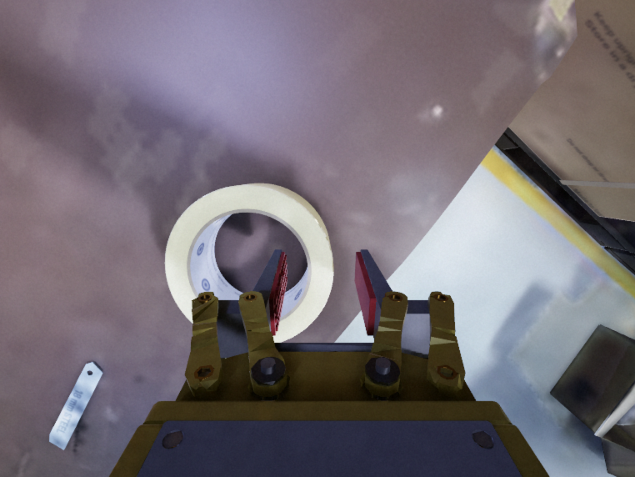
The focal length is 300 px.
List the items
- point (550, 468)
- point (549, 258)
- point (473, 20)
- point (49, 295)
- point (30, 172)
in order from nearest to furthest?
point (473, 20) < point (30, 172) < point (49, 295) < point (549, 258) < point (550, 468)

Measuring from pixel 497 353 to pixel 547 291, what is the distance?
27.1 cm

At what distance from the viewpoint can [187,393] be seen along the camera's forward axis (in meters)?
0.09

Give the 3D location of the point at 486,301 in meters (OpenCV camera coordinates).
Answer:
(0.574, 0.214, 1.038)

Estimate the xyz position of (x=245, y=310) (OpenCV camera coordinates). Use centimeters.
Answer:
(-2.9, 2.9, 12.4)

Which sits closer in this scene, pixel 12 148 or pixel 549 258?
pixel 12 148

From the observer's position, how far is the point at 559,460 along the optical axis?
1.17 metres

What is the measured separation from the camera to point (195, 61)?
215 millimetres

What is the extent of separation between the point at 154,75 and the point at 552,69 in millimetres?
283

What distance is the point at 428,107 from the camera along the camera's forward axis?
22.2 cm

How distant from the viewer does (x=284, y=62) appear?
216 millimetres

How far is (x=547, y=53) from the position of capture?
215 millimetres

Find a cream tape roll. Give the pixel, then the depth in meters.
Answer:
(201, 268), 0.215 meters

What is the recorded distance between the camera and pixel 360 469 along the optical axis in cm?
6.4

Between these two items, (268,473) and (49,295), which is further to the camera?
(49,295)

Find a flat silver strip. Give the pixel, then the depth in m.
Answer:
[65, 417], 0.271 m

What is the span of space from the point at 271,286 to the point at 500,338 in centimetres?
117.6

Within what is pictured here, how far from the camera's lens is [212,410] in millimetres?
77

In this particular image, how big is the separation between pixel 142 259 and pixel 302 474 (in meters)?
0.23
